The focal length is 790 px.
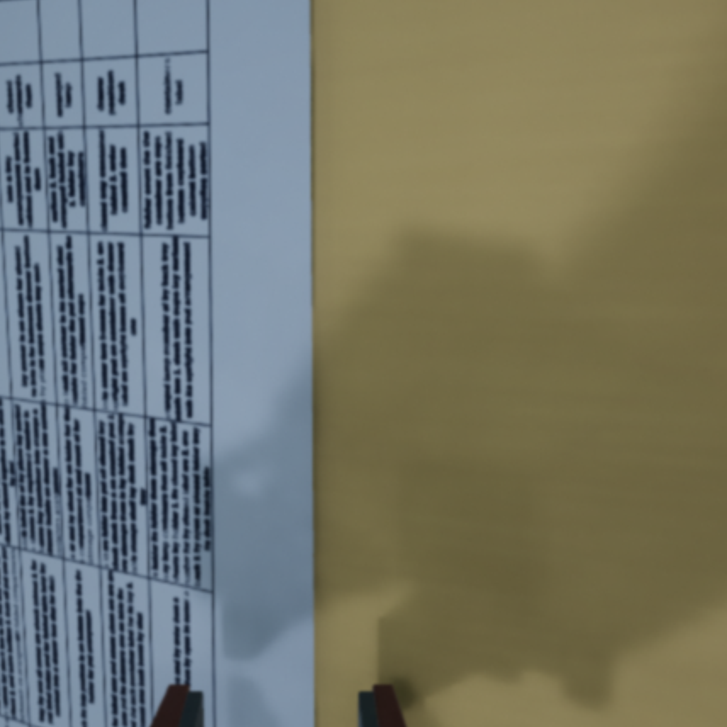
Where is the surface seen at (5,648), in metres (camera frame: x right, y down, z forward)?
(-0.102, 0.081, 0.217)

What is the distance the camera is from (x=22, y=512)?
20.7 cm

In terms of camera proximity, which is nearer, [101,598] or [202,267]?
[202,267]

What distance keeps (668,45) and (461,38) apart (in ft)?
0.123

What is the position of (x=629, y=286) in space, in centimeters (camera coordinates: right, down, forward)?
(5.0, -1.5, 15.4)

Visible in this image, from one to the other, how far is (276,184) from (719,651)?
0.130m

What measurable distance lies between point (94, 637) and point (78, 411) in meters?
0.062

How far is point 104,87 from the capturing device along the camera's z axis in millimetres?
181

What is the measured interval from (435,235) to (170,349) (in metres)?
0.068

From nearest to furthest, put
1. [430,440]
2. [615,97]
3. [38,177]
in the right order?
[615,97] < [430,440] < [38,177]

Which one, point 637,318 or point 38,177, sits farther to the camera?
point 38,177

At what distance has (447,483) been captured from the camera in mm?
171

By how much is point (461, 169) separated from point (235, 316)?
5.9cm

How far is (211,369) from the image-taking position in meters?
0.182

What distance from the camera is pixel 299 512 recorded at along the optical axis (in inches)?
7.09

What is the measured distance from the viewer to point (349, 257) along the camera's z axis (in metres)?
0.171

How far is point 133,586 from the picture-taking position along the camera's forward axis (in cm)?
19.9

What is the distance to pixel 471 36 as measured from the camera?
0.514ft

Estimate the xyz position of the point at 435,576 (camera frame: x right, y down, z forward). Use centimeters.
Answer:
(1.6, 4.7, 17.4)

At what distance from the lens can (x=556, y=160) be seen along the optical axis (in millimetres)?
155

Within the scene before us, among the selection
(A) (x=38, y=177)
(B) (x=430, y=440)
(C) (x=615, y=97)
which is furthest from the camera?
(A) (x=38, y=177)

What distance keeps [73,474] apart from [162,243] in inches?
2.60
